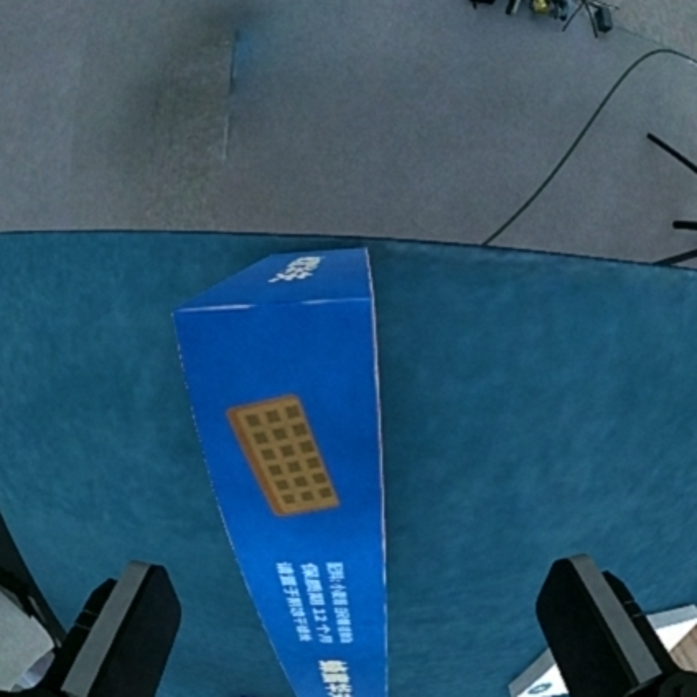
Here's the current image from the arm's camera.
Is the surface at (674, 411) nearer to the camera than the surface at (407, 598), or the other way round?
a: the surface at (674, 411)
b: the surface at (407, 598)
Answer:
a: the surface at (674, 411)
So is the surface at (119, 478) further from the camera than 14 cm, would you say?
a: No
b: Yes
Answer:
b: Yes
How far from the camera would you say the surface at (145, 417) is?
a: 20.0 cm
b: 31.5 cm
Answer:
a: 20.0 cm
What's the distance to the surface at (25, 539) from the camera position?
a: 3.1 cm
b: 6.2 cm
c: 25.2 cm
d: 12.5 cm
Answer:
c: 25.2 cm
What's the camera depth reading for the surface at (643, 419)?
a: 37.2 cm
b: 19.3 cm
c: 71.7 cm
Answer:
b: 19.3 cm
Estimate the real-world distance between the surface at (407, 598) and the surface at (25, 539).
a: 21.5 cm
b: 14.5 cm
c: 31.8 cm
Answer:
c: 31.8 cm
